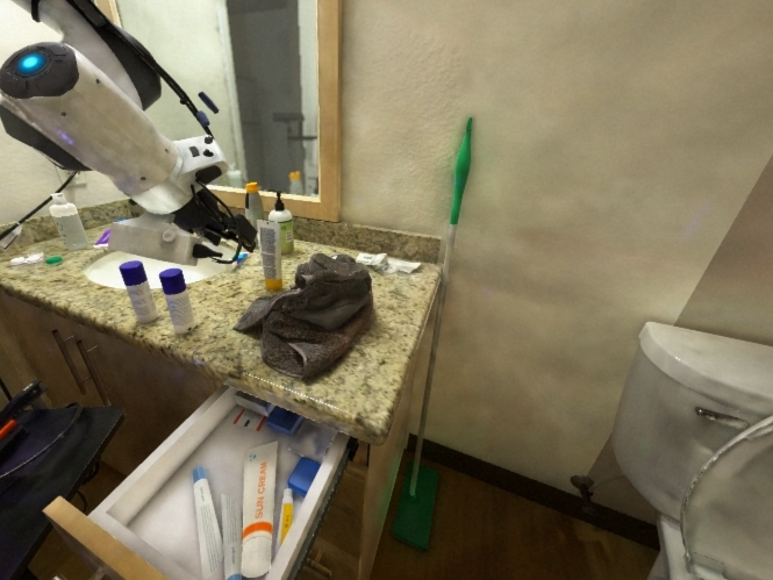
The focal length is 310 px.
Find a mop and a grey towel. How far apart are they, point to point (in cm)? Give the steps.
Mop: at (420, 507), depth ≈ 102.8 cm
Grey towel: at (321, 303), depth ≈ 52.5 cm
Gap in the image plane ≈ 80.0 cm
Depth gap = 102.8 - 52.5 = 50.3 cm
Distance = √(gap in the image plane² + depth gap²) = √(80.0² + 50.3²) = 94.5 cm
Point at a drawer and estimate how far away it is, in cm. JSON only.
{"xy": [134, 524], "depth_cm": 40.3}
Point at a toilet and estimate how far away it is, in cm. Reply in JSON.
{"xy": [750, 384], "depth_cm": 52.9}
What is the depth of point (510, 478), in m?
1.07
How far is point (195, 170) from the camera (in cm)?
38.9
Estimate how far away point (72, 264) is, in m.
0.83
